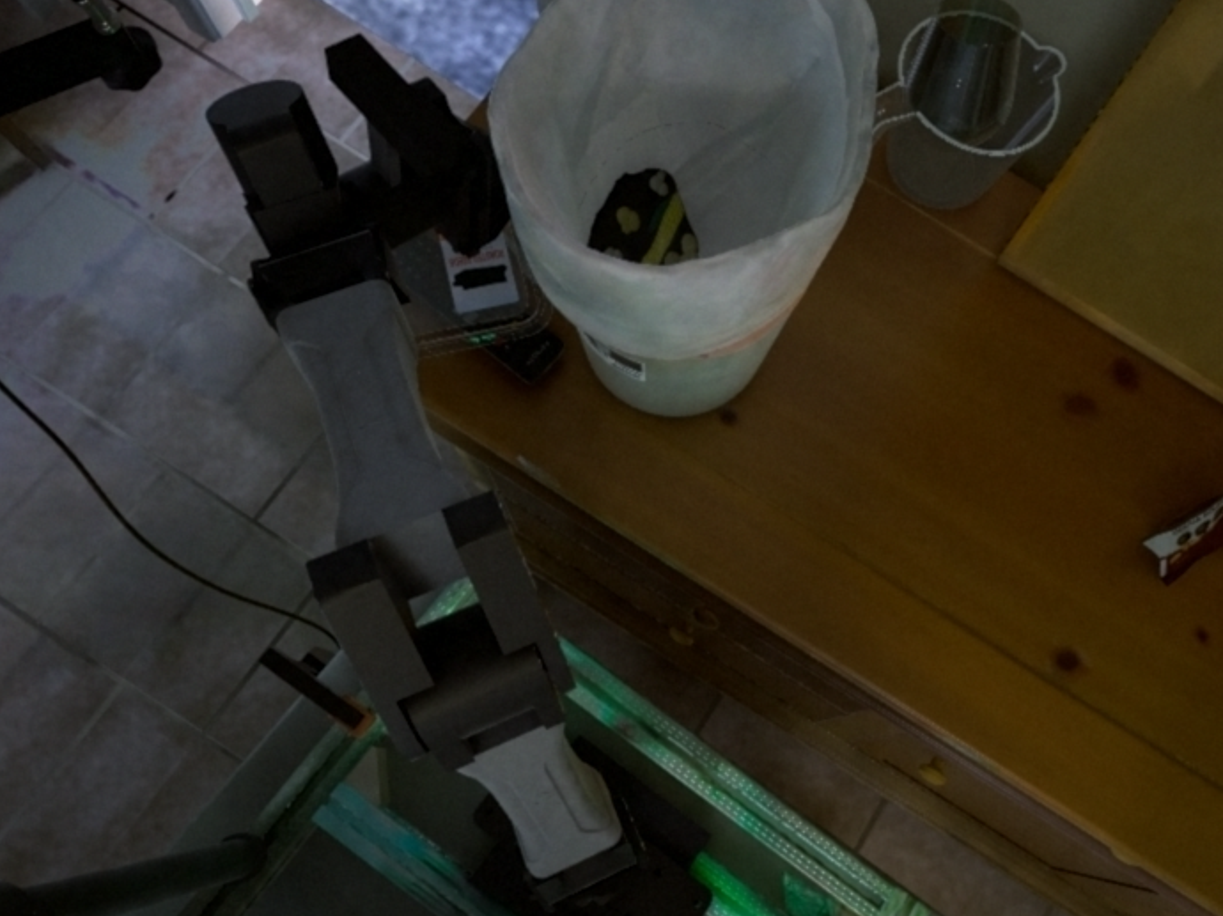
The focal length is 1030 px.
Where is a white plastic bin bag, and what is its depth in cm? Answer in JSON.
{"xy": [807, 94], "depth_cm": 66.4}
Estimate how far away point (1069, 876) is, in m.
1.493
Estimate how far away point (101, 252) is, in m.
1.744
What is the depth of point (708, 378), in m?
0.755
